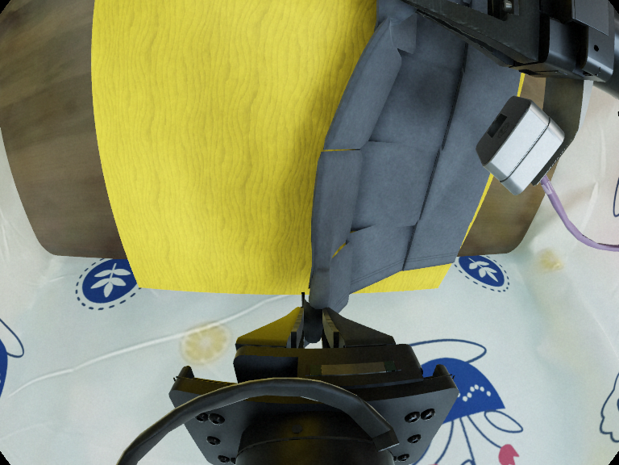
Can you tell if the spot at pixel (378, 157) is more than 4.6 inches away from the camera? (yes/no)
Yes
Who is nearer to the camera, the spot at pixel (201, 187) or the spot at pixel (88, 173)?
The spot at pixel (201, 187) is the nearer one.
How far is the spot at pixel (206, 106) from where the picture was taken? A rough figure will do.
I'd say 7 inches.
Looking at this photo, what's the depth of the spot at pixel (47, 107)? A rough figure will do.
About 8 inches.
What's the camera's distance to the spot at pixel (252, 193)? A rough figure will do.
About 8 inches.
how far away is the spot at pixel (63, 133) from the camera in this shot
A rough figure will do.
Looks like 9 inches.
